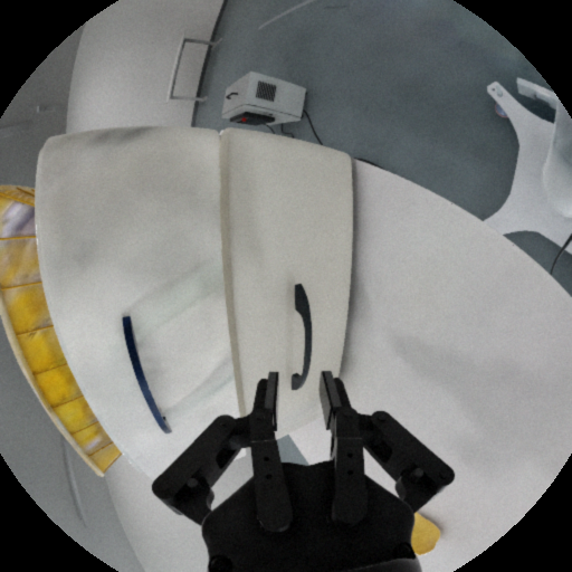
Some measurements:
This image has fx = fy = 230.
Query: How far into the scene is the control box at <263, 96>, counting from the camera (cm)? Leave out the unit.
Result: 105.3
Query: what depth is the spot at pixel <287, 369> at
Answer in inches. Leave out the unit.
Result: 9.8
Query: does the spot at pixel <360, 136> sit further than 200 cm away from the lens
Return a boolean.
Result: False
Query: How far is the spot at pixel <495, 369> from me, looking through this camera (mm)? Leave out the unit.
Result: 135
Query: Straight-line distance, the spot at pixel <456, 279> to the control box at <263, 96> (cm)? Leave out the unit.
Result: 148.2
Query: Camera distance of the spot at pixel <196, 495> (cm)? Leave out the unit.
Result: 6.3
